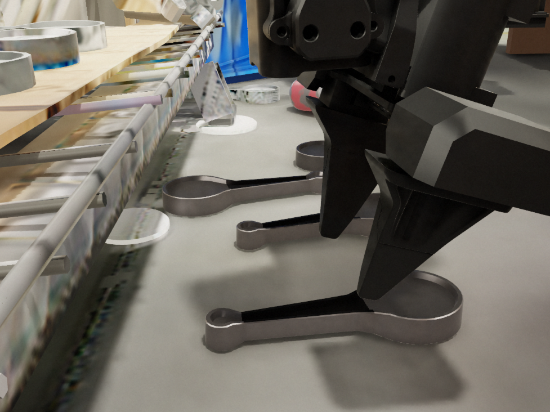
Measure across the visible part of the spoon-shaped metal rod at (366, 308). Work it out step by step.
Physical size: about 13.7 cm
Edges: (206, 314), (463, 305)
Size in pixels = sqrt((463 - 206)^2 + (314 - 305)^2) = 257 px
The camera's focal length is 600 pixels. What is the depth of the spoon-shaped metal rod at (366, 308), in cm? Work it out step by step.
Depth = focal length * physical size / size in pixels = 600 * 13.7 / 257 = 32.0 cm
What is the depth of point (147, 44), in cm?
42.0
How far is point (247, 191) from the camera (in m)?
0.49
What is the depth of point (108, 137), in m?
0.29
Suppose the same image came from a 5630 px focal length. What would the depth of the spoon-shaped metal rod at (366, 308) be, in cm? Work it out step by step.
Depth = focal length * physical size / size in pixels = 5630 * 13.7 / 257 = 300.1 cm
